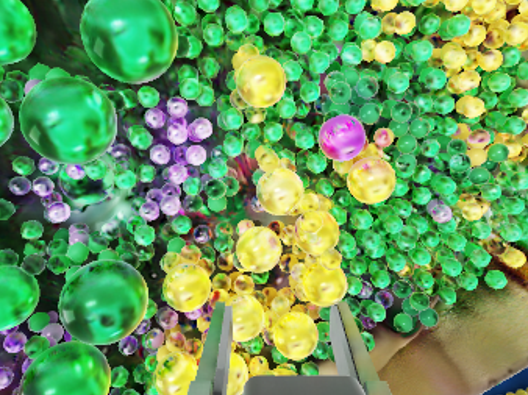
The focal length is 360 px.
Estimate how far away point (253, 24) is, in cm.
24.3
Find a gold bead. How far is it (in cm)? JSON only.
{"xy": [263, 72], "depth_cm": 20.1}
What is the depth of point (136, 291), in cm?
21.4
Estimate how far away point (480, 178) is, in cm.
26.1
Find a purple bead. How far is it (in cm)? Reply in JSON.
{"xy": [341, 128], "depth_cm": 22.0}
